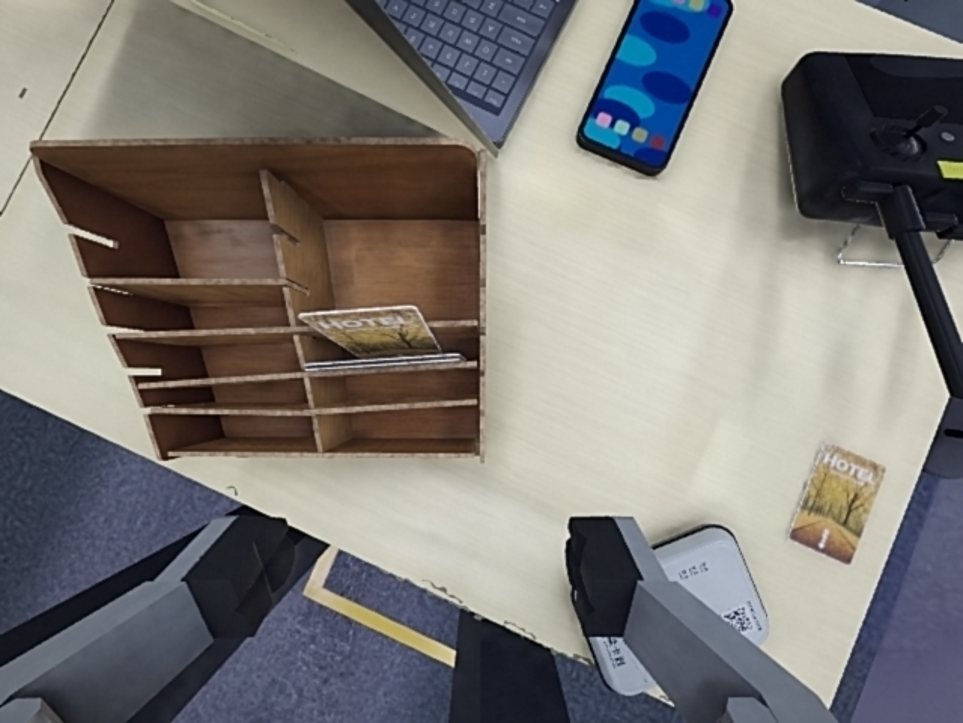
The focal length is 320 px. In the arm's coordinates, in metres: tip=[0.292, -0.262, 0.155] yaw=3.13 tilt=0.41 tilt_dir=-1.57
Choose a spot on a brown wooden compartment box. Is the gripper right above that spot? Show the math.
Brown wooden compartment box: at (233, 353)
Where the gripper would land: (465, 428)
Gap right in the picture ~ -0.162 m
Gap up in the picture ~ 0.056 m
Picture right, in the arm's axes = (cos(yaw), sin(yaw)) = (cos(3.13), sin(3.13)) = (-1.000, 0.012)
Picture up, in the arm's axes = (-sin(yaw), cos(yaw)) = (-0.012, -1.000)
Move = gap right * picture right + gap up * picture up = -0.162 * (-1.000, 0.012) + 0.056 * (-0.012, -1.000) = (0.161, -0.058) m
Target = tip + move = (0.292, -0.262) + (0.161, -0.058) = (0.453, -0.320) m
Length of the move = sqrt(0.161**2 + (-0.058)**2) = 0.171 m
Lined up (within 0.02 m)? 0.171 >= 0.02, so no
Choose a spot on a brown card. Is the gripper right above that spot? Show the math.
Brown card: at (835, 476)
Where the gripper would land: (465, 428)
Gap right in the picture ~ 0.299 m
Gap up in the picture ~ -0.044 m
Picture right, in the arm's axes = (cos(yaw), sin(yaw)) = (cos(3.13), sin(3.13)) = (-1.000, 0.012)
Picture up, in the arm's axes = (-sin(yaw), cos(yaw)) = (-0.012, -1.000)
Move = gap right * picture right + gap up * picture up = 0.299 * (-1.000, 0.012) + (-0.044) * (-0.012, -1.000) = (-0.298, 0.048) m
Target = tip + move = (0.292, -0.262) + (-0.298, 0.048) = (-0.006, -0.214) m
Length of the move = sqrt((-0.298)**2 + 0.048**2) = 0.302 m
Lined up (within 0.02 m)? 0.302 >= 0.02, so no
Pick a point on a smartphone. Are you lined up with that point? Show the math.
Smartphone: at (629, 127)
Where the gripper would land: (465, 428)
Gap right in the picture ~ 0.136 m
Gap up in the picture ~ 0.245 m
Picture right, in the arm's axes = (cos(yaw), sin(yaw)) = (cos(3.13), sin(3.13)) = (-1.000, 0.012)
Picture up, in the arm's axes = (-sin(yaw), cos(yaw)) = (-0.012, -1.000)
Move = gap right * picture right + gap up * picture up = 0.136 * (-1.000, 0.012) + 0.245 * (-0.012, -1.000) = (-0.139, -0.243) m
Target = tip + move = (0.292, -0.262) + (-0.139, -0.243) = (0.153, -0.505) m
Length of the move = sqrt((-0.139)**2 + (-0.243)**2) = 0.280 m
Lined up (within 0.02 m)? 0.280 >= 0.02, so no
